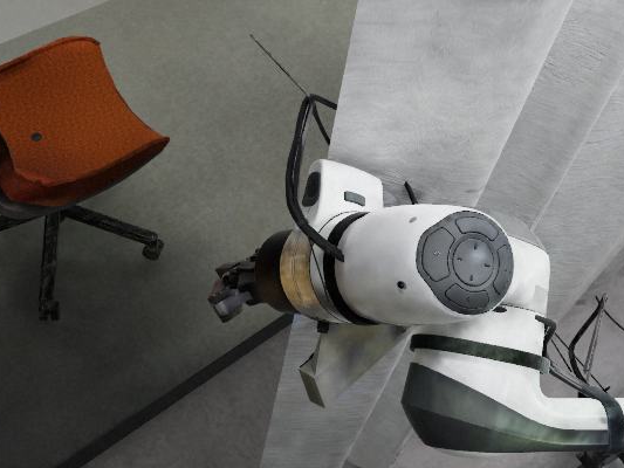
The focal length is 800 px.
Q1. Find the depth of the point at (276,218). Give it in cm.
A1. 260.1

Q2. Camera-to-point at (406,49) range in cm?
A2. 58.2

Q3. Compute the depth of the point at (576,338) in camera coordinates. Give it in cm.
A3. 87.8

